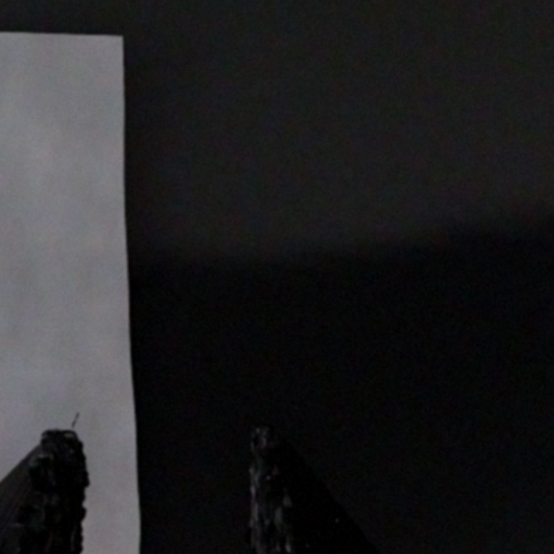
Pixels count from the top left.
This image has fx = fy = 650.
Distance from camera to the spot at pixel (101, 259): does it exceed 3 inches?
Yes.
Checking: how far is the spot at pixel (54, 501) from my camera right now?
3.1 inches.
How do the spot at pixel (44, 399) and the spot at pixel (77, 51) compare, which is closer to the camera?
The spot at pixel (77, 51).
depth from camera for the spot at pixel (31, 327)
4.5 inches.
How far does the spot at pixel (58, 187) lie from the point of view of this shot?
4.1 inches.
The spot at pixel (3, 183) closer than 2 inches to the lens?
No.
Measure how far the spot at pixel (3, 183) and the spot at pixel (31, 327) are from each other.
1.1 inches.
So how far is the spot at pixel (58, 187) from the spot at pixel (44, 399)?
1.7 inches.
